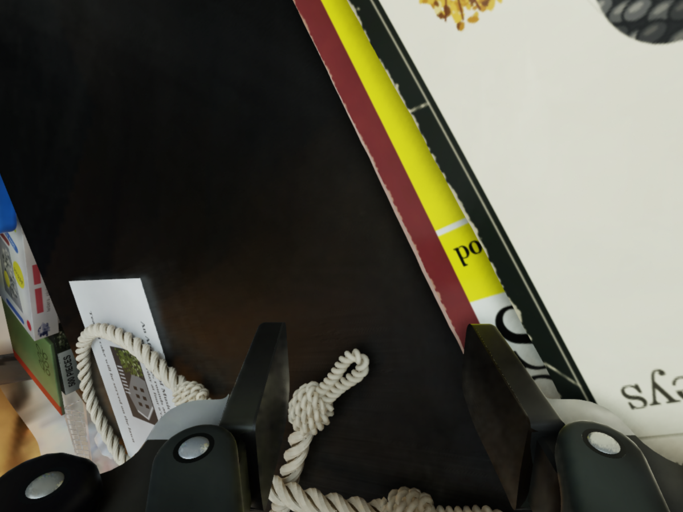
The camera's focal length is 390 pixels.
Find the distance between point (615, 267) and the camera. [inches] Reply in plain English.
About 3.1 inches from the camera.
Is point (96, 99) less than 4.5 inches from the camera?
no
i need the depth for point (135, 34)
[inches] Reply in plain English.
About 7.9 inches from the camera.
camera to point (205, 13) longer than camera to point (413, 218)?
yes
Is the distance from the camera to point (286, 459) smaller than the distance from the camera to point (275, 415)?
no
